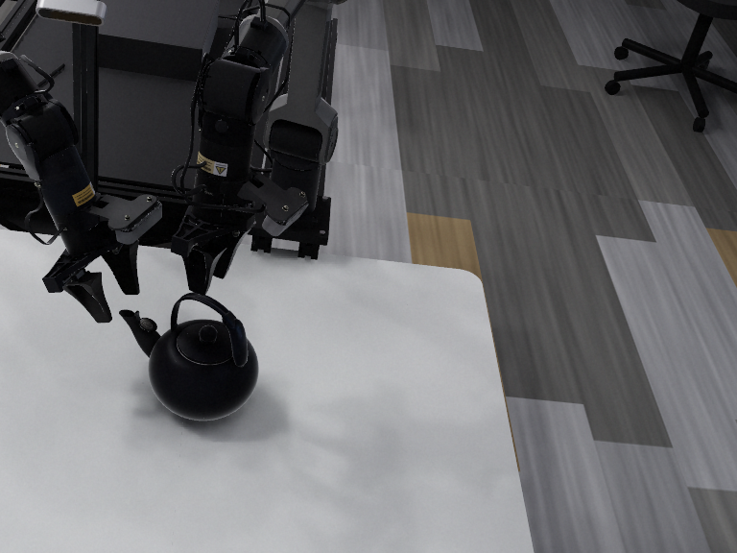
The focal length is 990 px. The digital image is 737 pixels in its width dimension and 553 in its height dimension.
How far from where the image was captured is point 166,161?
64.81 inches

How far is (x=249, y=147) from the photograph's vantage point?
1056 millimetres

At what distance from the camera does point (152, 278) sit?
1416mm

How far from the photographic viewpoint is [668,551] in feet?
7.088

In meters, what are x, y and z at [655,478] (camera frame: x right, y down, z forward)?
(0.669, 0.470, 2.326)

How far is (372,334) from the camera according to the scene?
140.2 cm

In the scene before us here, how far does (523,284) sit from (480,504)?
1695 mm

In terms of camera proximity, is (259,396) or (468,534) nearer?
(468,534)

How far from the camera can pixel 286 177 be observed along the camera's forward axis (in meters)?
1.438

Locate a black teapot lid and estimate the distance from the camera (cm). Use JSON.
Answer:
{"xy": [206, 347], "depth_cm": 119.0}

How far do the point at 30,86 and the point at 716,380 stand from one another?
6.802ft

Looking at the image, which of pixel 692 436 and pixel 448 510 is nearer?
pixel 448 510

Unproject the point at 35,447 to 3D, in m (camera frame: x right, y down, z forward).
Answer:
(-0.385, 0.198, 1.145)

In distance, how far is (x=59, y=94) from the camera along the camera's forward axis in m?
1.759

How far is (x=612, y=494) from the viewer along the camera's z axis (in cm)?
226.3

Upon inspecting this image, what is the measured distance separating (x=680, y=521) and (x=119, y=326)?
1455 millimetres

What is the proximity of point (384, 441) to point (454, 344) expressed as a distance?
0.227 metres

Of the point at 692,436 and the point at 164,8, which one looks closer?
the point at 164,8
